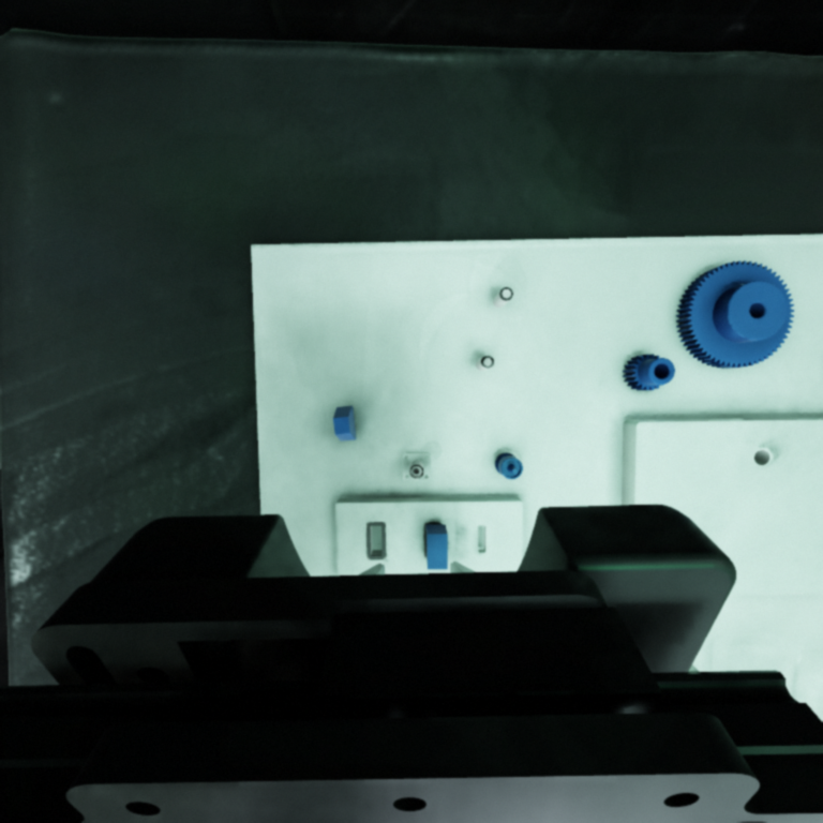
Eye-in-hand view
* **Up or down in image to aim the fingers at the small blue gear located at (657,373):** up
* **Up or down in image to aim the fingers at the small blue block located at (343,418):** up
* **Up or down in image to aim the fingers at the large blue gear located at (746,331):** up
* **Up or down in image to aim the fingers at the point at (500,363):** up
